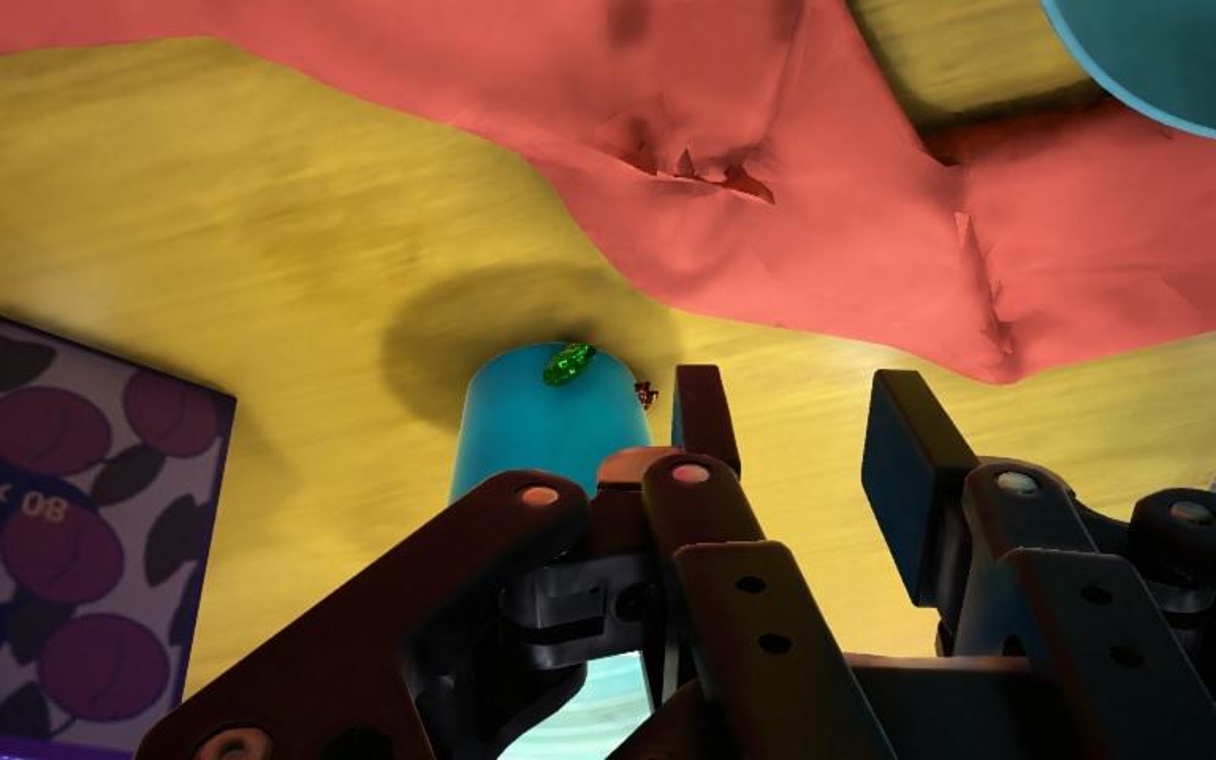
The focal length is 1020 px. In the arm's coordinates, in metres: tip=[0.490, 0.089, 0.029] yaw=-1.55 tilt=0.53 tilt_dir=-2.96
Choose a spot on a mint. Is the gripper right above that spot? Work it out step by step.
Mint: pixel (566, 360)
Going straight down, the gripper lands at: (724, 112)
Gap right in the image ≈ -0.035 m
Gap up in the image ≈ -0.111 m
Image right, in the arm's axes = (cos(yaw), sin(yaw)) = (cos(-1.55), sin(-1.55)) = (0.021, -1.000)
Image up, in the arm's axes = (-sin(yaw), cos(yaw)) = (1.000, 0.021)
Move = gap right × image right + gap up × image up = -0.035 × (0.021, -1.000) + (-0.111) × (1.000, 0.021) = (-0.112, 0.033) m
New position = tip + move = (0.490, 0.089) + (-0.112, 0.033) = (0.378, 0.122) m
Distance to move = √((-0.112)² + 0.033²) = 0.117 m
Lined up (within 0.02 m)? 0.117 ≥ 0.02, so no
